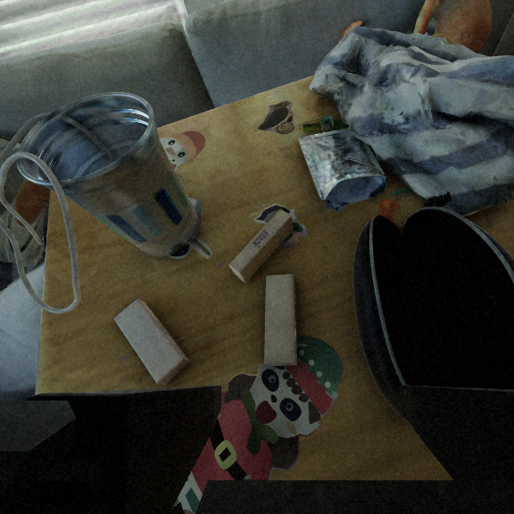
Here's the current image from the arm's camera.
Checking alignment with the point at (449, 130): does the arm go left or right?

right

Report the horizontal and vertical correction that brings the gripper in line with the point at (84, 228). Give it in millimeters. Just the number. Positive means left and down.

[+244, -108]

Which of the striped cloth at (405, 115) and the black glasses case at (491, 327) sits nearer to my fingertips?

black glasses case

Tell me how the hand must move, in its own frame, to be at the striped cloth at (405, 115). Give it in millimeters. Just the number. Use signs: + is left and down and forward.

[-107, -213, +131]

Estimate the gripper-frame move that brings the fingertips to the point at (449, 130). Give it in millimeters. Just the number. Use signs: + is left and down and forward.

[-134, -185, +105]

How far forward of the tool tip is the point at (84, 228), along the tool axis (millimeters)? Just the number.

182

